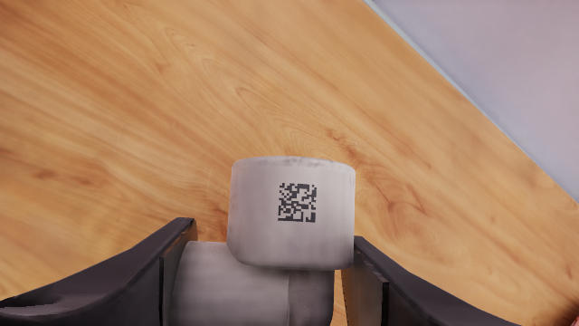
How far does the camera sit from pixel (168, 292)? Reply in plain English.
I'd estimate 11.0 cm.
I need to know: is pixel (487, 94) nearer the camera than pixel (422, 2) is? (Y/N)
N
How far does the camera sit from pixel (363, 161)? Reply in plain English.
38.7 cm or so.
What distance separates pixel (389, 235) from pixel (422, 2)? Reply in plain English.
It's about 22.1 cm.
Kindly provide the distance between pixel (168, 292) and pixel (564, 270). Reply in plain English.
Roughly 55.4 cm.
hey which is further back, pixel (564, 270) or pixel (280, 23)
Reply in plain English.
Pixel (564, 270), I'd say.
